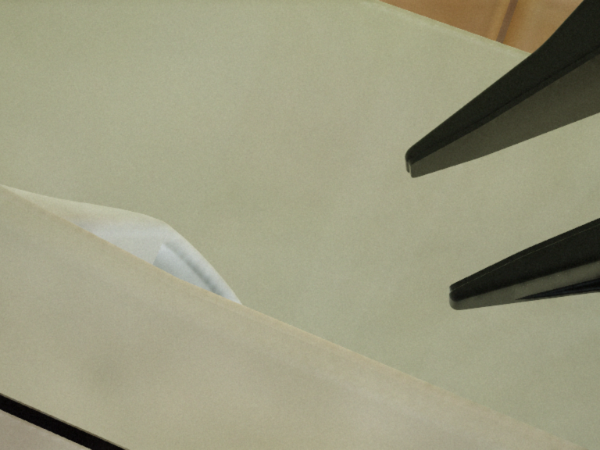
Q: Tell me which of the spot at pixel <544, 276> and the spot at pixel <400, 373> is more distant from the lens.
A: The spot at pixel <544, 276>
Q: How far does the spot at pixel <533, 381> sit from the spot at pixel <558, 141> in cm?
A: 6.6 centimeters
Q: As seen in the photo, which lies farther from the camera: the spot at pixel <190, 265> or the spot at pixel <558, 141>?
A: The spot at pixel <558, 141>
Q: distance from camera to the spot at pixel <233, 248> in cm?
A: 56.3 centimeters
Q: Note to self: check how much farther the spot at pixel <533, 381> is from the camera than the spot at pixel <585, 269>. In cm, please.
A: 17.2 centimeters
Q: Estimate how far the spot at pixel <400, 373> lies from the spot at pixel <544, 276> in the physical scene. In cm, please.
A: 12.9 centimeters
